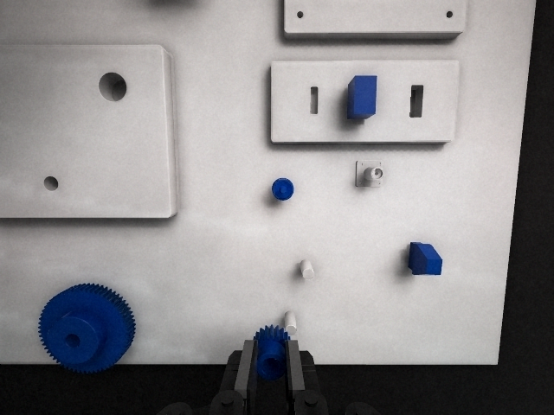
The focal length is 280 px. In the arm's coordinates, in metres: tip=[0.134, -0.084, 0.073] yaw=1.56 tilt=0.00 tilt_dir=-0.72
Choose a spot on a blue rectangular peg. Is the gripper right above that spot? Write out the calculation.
Blue rectangular peg: pixel (365, 98)
Spot straight below the gripper: (273, 309)
Error right in the image: about 0.053 m
Error up in the image: about 0.141 m
Image right, in the arm's axes = (cos(yaw), sin(yaw)) = (cos(1.56), sin(1.56)) = (0.011, 1.000)
Image up, in the arm's axes = (-sin(yaw), cos(yaw)) = (-1.000, 0.011)
Move = error right * image right + error up * image up = 0.053 * (0.011, 1.000) + 0.141 * (-1.000, 0.011) = (-0.140, 0.055) m
Goal = tip + move = (0.134, -0.084) + (-0.140, 0.055) = (-0.006, -0.029) m
Distance to move = sqrt((-0.140)^2 + 0.055^2) = 0.150 m
Lined up (within 0.02 m)? 0.150 >= 0.02, so no
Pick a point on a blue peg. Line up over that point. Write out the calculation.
Blue peg: pixel (428, 257)
Spot straight below the gripper: (273, 309)
Error right in the image: about 0.096 m
Error up in the image: about 0.047 m
Image right, in the arm's axes = (cos(yaw), sin(yaw)) = (cos(1.56), sin(1.56)) = (0.011, 1.000)
Image up, in the arm's axes = (-sin(yaw), cos(yaw)) = (-1.000, 0.011)
Move = error right * image right + error up * image up = 0.096 * (0.011, 1.000) + 0.047 * (-1.000, 0.011) = (-0.046, 0.097) m
Goal = tip + move = (0.134, -0.084) + (-0.046, 0.097) = (0.088, 0.013) m
Distance to move = sqrt((-0.046)^2 + 0.097^2) = 0.107 m
Lined up already (within 0.02 m)? 0.107 >= 0.02, so no
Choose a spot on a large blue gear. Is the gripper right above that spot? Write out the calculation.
Large blue gear: pixel (93, 330)
Spot straight below the gripper: (273, 309)
Error right in the image: about -0.116 m
Error up in the image: about -0.004 m
Image right, in the arm's axes = (cos(yaw), sin(yaw)) = (cos(1.56), sin(1.56)) = (0.011, 1.000)
Image up, in the arm's axes = (-sin(yaw), cos(yaw)) = (-1.000, 0.011)
Move = error right * image right + error up * image up = -0.116 * (0.011, 1.000) + (-0.004) * (-1.000, 0.011) = (0.003, -0.116) m
Goal = tip + move = (0.134, -0.084) + (0.003, -0.116) = (0.137, -0.200) m
Distance to move = sqrt(0.003^2 + (-0.116)^2) = 0.116 m
Lined up (within 0.02 m)? 0.116 >= 0.02, so no
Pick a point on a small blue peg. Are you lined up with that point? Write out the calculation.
Small blue peg: pixel (282, 186)
Spot straight below the gripper: (273, 309)
Error right in the image: about 0.007 m
Error up in the image: about 0.089 m
Image right, in the arm's axes = (cos(yaw), sin(yaw)) = (cos(1.56), sin(1.56)) = (0.011, 1.000)
Image up, in the arm's axes = (-sin(yaw), cos(yaw)) = (-1.000, 0.011)
Move = error right * image right + error up * image up = 0.007 * (0.011, 1.000) + 0.089 * (-1.000, 0.011) = (-0.089, 0.008) m
Goal = tip + move = (0.134, -0.084) + (-0.089, 0.008) = (0.045, -0.076) m
Distance to move = sqrt((-0.089)^2 + 0.008^2) = 0.089 m
Lined up (within 0.02 m)? 0.089 >= 0.02, so no
